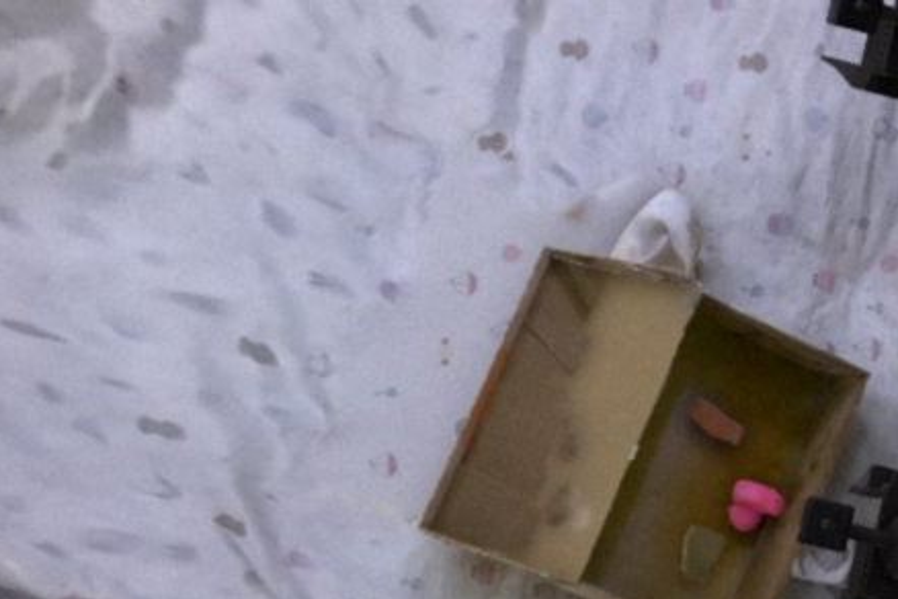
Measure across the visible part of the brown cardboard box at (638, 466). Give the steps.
True size ≈ 29.9 cm
Edge pixels: (584, 597), (711, 293)
Size in pixels = sqrt((711 - 584)^2 + (597 - 293)^2) = 329 px
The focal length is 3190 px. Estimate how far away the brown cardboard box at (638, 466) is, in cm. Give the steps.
Distance from the camera = focal length * true size / size in pixels = 3190 * 29.9 / 329 = 289.9 cm
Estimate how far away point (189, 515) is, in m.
2.89
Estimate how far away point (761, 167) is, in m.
2.96
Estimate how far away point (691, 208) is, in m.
2.97
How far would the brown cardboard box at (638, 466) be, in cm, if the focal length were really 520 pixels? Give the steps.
Distance from the camera = focal length * true size / size in pixels = 520 * 29.9 / 329 = 47.3 cm
